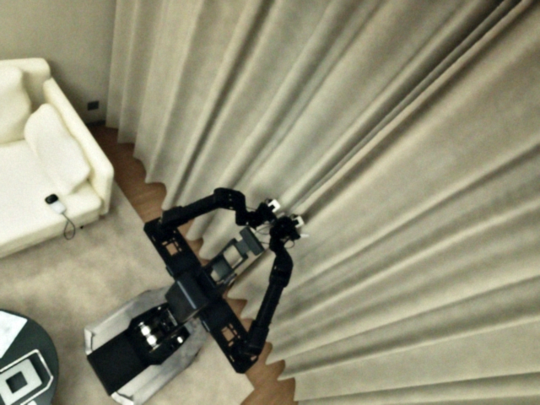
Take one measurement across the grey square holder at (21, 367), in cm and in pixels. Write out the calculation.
Physical span: about 13.3 cm
Edges: (10, 369), (25, 395)
Span in the image = sqrt((25 - 10)^2 + (395 - 369)^2) = 30 px
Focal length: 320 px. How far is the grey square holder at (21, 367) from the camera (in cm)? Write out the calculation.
Distance from the camera = focal length * physical span / span in the image = 320 * 13.3 / 30 = 141.9 cm
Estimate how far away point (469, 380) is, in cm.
135.4
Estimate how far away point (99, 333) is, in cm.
181.4
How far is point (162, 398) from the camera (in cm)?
200.4
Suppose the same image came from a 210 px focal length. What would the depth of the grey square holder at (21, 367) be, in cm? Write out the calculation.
Distance from the camera = focal length * physical span / span in the image = 210 * 13.3 / 30 = 93.1 cm
